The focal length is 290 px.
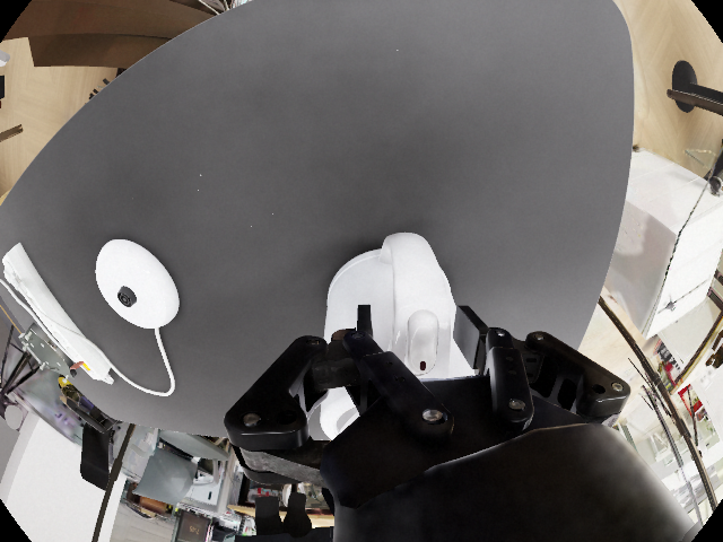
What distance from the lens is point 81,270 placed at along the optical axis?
301mm

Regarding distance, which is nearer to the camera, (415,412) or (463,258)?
(415,412)

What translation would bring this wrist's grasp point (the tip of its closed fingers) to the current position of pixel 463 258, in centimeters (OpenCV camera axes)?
(7.7, -4.2, 12.3)

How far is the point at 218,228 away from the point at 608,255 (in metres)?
0.469

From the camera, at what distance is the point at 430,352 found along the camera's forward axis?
147 mm

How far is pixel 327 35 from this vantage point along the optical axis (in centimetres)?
17.5

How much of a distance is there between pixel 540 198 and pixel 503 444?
0.284 m

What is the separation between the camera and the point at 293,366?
9.7 cm

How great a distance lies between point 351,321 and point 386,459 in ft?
0.526

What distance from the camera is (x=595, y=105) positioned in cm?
19.0

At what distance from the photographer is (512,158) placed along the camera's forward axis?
0.231m

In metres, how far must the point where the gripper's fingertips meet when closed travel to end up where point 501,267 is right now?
0.183

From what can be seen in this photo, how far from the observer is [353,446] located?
0.066 metres

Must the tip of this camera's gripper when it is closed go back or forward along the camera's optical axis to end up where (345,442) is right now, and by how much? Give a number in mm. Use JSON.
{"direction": "back", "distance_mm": 103}

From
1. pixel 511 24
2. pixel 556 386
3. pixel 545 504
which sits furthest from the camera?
pixel 511 24

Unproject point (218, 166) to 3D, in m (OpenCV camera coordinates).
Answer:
(-0.131, -0.095, 0.236)

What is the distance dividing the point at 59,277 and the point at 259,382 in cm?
52.7

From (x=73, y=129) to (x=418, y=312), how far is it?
401 millimetres

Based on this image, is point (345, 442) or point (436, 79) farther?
point (436, 79)

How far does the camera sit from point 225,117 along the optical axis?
211 mm

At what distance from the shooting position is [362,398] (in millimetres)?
103

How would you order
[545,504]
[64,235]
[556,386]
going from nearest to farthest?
[545,504], [556,386], [64,235]

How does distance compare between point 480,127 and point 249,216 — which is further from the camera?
point 249,216

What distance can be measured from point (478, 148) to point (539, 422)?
0.744 ft

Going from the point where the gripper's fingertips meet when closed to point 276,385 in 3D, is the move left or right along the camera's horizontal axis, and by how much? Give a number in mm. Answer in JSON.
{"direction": "left", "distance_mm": 57}

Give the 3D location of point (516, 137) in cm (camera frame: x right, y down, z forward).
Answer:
(13.9, -12.0, 22.0)

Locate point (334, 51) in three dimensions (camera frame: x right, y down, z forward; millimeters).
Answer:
(-21, -170, 184)
